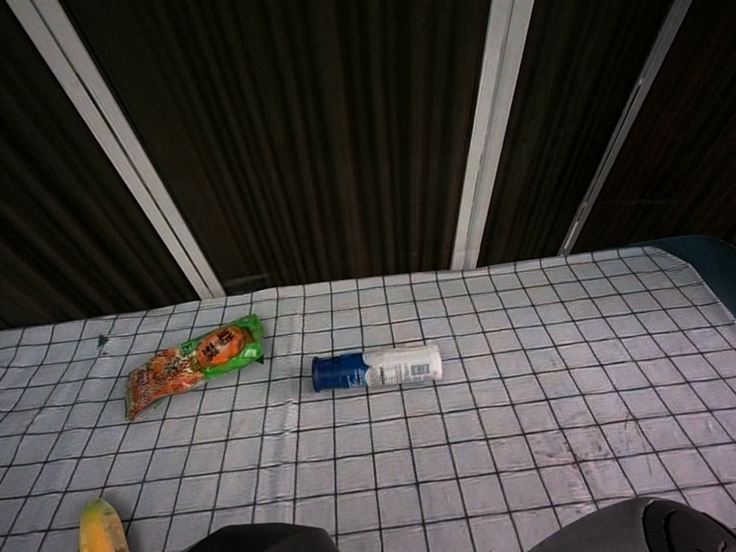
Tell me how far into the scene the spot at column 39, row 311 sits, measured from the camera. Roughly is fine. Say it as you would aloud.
twenty-three inches
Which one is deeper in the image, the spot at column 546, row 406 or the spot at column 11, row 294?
the spot at column 11, row 294
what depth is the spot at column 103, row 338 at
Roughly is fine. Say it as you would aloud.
twenty-two inches
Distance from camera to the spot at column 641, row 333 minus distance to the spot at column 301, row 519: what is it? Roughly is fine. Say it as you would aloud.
five inches
